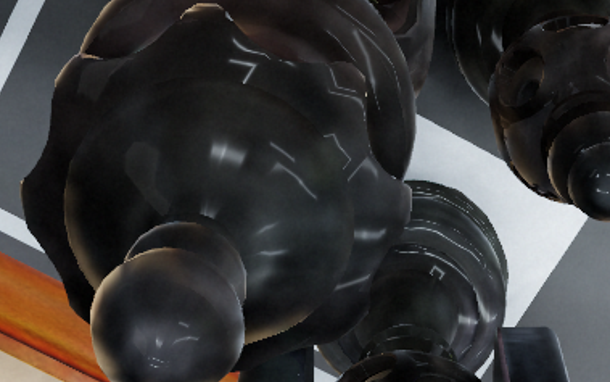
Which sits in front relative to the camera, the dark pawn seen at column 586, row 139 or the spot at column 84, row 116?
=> The spot at column 84, row 116
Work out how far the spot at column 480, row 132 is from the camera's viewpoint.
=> Roughly 20.9 centimeters
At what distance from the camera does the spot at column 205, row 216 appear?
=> Roughly 9.7 centimeters
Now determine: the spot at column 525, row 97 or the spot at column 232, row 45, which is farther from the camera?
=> The spot at column 525, row 97
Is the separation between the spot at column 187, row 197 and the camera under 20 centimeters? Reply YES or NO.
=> YES
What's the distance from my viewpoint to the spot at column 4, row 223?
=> Roughly 22.0 centimeters
